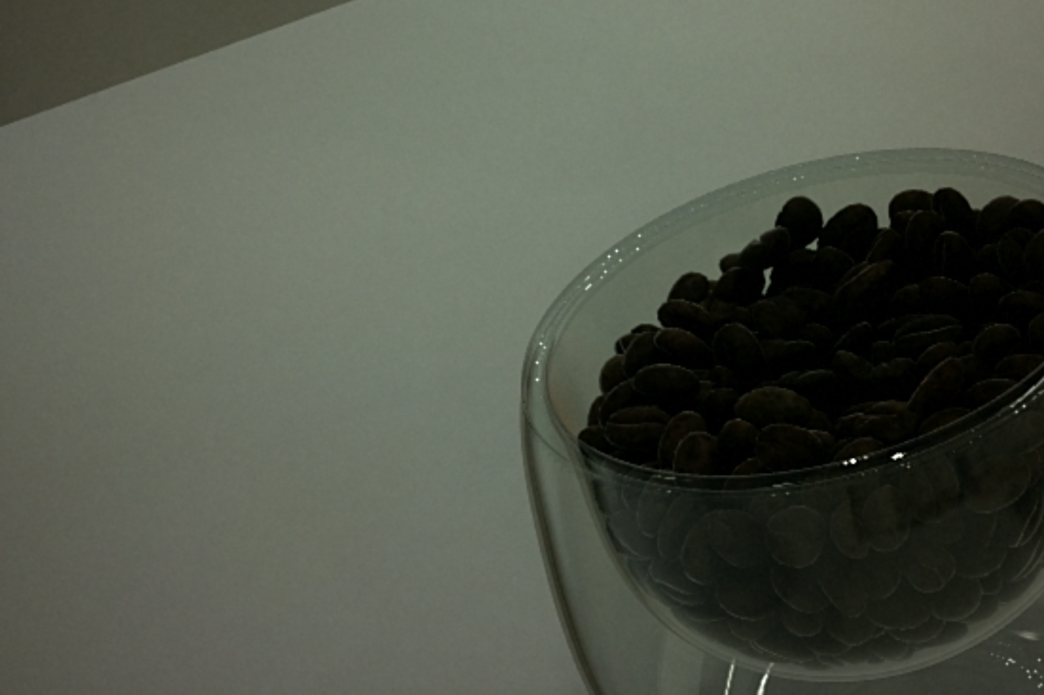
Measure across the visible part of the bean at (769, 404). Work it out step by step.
True size ~ 1.0 cm
Opposite edges: (741, 400), (812, 411)
Size in pixels = sqrt((812 - 741)**2 + (411 - 400)**2) = 72 px
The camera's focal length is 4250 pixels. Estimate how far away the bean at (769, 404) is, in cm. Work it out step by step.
Depth = focal length * true size / size in pixels = 4250 * 1.0 / 72 = 59.0 cm
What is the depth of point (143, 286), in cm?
82.5
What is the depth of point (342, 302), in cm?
80.2
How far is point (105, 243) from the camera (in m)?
0.844
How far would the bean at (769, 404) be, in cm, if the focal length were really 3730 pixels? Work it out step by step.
Depth = focal length * true size / size in pixels = 3730 * 1.0 / 72 = 51.8 cm
